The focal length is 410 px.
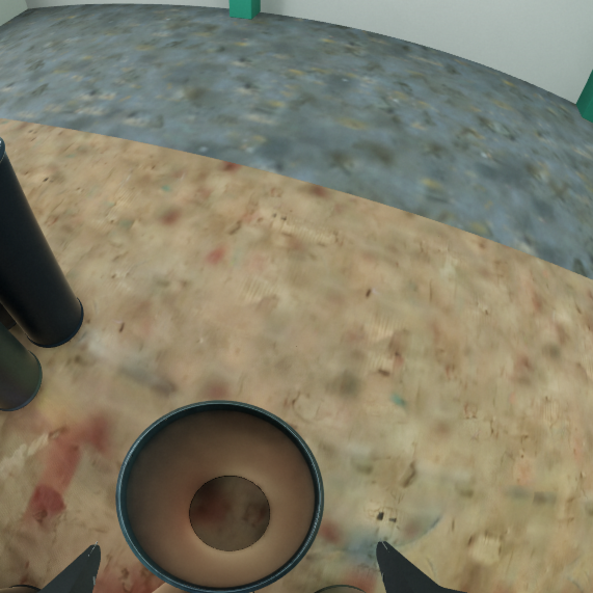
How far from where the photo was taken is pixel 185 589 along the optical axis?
0.13 meters

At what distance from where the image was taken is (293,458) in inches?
7.66

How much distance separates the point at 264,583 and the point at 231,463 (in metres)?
0.20

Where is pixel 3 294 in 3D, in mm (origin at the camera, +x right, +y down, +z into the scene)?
(-298, 3, 339)

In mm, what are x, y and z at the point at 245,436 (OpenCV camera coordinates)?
(-27, 81, 224)

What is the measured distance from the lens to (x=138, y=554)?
0.13 m

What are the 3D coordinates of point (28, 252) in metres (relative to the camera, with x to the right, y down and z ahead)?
(-0.255, -0.038, 0.326)

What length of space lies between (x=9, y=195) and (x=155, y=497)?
27.2 cm

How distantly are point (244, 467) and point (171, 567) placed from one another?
18.2 centimetres

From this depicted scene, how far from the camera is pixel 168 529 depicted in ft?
0.75

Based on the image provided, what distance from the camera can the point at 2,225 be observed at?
281 millimetres

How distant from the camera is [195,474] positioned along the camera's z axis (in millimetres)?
311

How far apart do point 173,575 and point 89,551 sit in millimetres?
67

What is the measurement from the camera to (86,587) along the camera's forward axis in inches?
3.11

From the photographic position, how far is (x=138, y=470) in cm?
17.0

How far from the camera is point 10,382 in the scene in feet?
1.16
